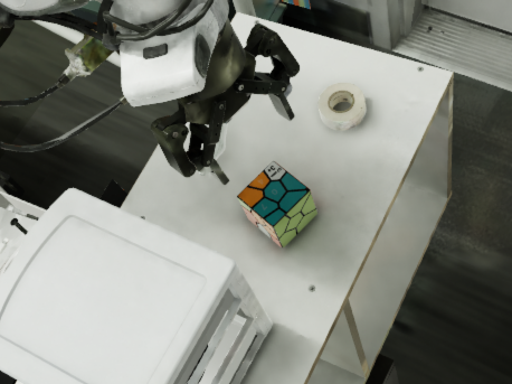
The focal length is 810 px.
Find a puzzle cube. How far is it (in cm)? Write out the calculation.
Position in the image: (268, 208)
Edges: (254, 179), (302, 227)
Span in the image = √((302 - 254)² + (227 - 179)²) = 68 px
Real span ≈ 7.7 cm
Distance from the camera = focal length × real span / span in the image = 810 × 7.7 / 68 = 91.7 cm
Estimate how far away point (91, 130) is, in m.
2.05
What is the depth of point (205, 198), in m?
0.95
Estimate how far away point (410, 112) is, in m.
0.94
